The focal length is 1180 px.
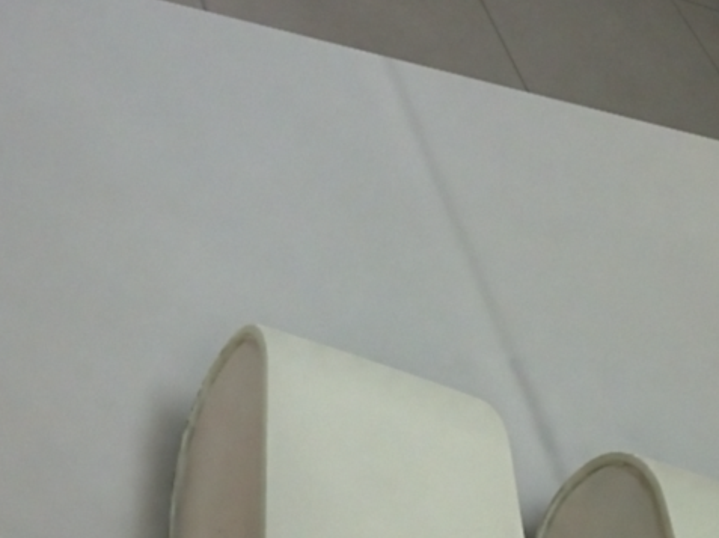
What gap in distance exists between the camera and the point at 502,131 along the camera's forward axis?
1.089 feet

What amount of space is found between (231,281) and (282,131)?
2.21 inches

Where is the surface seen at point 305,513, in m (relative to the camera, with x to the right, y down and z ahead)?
(-0.007, 0.032, 0.155)

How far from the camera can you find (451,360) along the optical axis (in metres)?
0.255

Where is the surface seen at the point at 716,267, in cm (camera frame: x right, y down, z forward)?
(9.9, 0.0, 34.0)

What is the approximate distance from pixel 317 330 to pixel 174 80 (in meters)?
0.074

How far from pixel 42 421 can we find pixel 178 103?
0.329 ft

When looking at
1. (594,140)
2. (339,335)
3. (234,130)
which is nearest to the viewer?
(339,335)

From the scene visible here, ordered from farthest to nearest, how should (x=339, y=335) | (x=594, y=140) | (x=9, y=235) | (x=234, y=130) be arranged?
1. (x=594, y=140)
2. (x=234, y=130)
3. (x=339, y=335)
4. (x=9, y=235)

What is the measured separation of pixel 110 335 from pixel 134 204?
0.121 feet

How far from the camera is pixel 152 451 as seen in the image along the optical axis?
199 mm

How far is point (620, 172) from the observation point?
0.349 metres

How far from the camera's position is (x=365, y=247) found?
26.7 cm

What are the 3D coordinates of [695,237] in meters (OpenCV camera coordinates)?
(0.094, -0.008, 0.345)

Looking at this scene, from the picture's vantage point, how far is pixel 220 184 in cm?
25.6

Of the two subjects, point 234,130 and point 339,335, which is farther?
point 234,130

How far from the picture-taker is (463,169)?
0.309m

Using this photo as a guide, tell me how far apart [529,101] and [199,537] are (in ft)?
0.692

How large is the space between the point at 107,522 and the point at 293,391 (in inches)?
1.64

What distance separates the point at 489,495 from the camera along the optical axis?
175 mm

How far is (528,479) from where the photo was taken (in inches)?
9.52

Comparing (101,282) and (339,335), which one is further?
(339,335)
